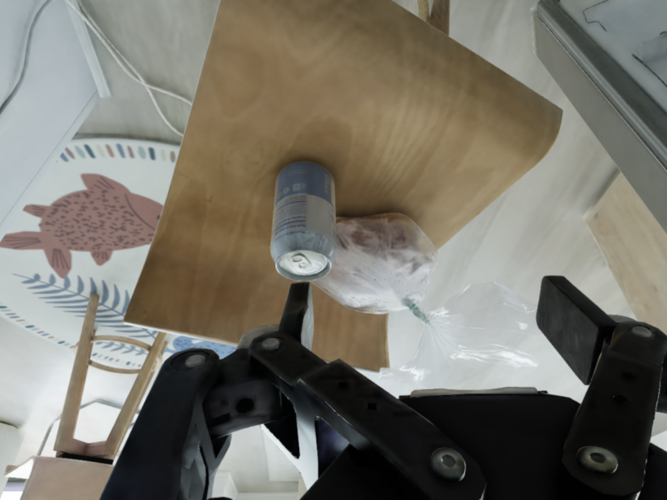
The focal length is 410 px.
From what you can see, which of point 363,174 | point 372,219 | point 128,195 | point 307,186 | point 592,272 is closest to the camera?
point 307,186

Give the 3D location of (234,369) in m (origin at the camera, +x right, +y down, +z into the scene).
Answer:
(-0.026, 0.031, 0.110)

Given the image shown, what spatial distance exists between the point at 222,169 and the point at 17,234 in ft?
4.278

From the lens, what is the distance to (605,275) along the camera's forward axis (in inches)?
63.25

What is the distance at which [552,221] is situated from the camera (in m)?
1.369

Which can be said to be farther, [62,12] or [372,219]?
[62,12]

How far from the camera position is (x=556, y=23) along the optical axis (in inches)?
26.91

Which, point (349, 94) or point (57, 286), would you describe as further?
point (57, 286)

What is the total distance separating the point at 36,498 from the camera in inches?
47.56

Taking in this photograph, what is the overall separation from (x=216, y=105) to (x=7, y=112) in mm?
551

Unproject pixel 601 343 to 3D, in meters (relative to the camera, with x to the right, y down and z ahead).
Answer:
(0.079, 0.027, 0.117)

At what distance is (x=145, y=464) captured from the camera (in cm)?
7.7

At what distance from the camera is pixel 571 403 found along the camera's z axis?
0.089m

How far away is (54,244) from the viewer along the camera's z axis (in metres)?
1.439

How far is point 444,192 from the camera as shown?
487mm

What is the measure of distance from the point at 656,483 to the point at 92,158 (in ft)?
4.399

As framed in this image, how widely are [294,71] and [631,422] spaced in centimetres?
36.5
